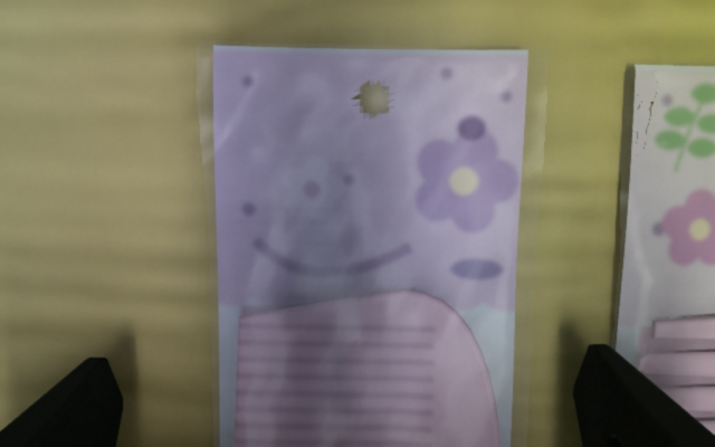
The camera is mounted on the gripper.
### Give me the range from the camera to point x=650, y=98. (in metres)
Approximately 0.109 m.

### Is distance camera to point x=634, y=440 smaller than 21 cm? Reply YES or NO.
YES

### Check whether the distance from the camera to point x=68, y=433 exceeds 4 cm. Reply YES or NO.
YES

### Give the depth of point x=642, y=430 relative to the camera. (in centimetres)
It's 8.4 cm away.

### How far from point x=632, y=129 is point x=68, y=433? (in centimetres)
It comes to 10.9 cm.

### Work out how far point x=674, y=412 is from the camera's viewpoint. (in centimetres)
Depth: 8.2 cm.

